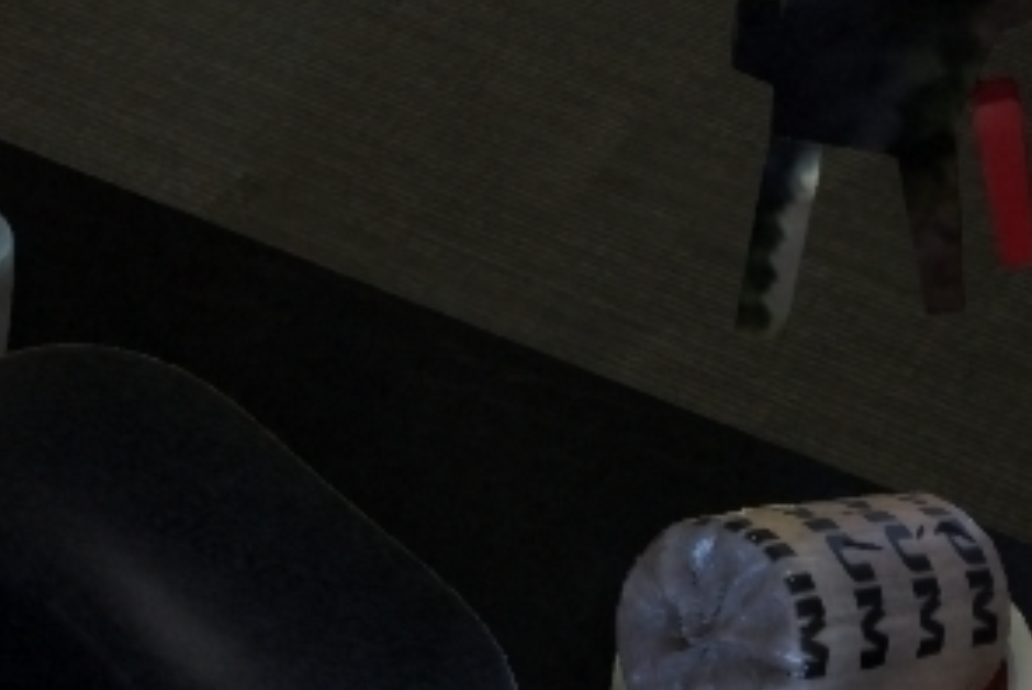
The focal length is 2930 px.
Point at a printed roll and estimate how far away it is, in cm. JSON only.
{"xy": [736, 674], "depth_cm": 59.1}
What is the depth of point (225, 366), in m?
0.723
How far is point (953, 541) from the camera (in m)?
0.633
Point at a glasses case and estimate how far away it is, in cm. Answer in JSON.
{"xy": [271, 656], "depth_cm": 58.6}
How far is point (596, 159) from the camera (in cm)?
204.3
